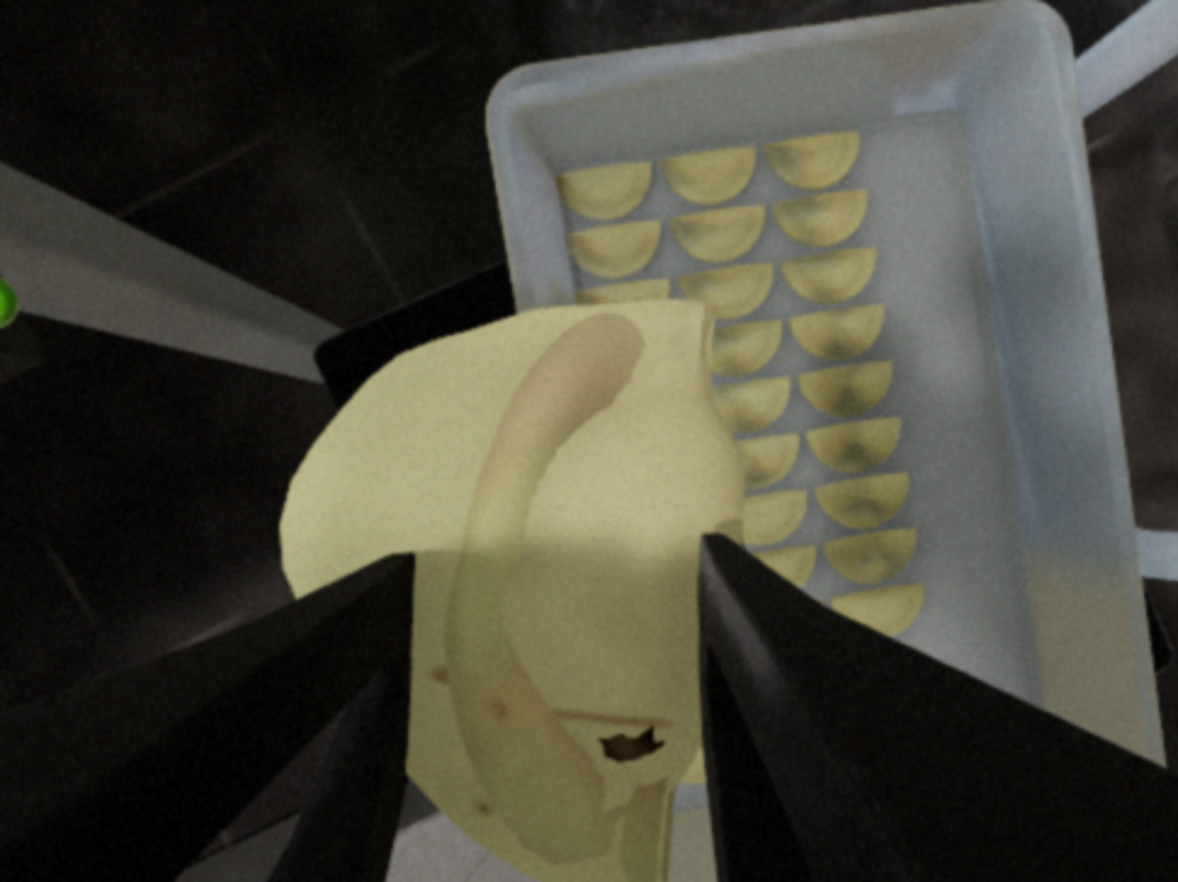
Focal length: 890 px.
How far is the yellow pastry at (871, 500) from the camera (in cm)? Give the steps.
Real size: about 4.4 cm
Edge pixels: (823, 509), (905, 495)
Size in the image = sqrt((905 - 823)^2 + (509 - 495)^2) = 83 px
Depth = focal length * real size / size in the image = 890 * 4.4 / 83 = 47.2 cm
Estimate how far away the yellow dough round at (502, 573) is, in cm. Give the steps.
Real size: about 6.6 cm
Edge pixels: (454, 823), (555, 306)
Size in the image = sqrt((555 - 454)^2 + (823 - 306)^2) = 527 px
Depth = focal length * real size / size in the image = 890 * 6.6 / 527 = 11.1 cm
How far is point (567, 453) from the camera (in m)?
0.11
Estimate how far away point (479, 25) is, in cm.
85.8
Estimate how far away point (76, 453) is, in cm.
85.4
